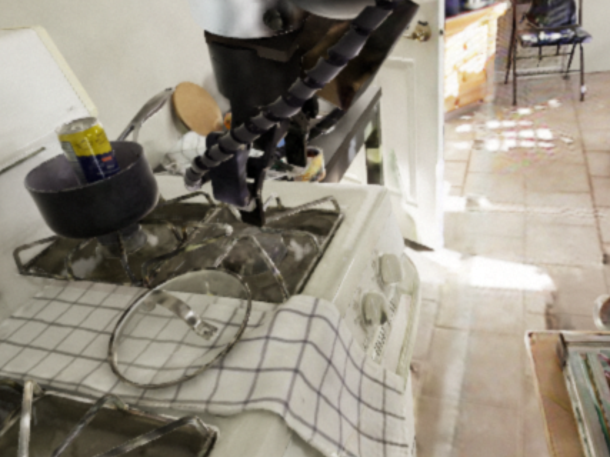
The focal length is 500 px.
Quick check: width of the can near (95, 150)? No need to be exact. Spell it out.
six centimetres
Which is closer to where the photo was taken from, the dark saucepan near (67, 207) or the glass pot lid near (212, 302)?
the glass pot lid
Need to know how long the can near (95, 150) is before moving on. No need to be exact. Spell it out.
nine centimetres
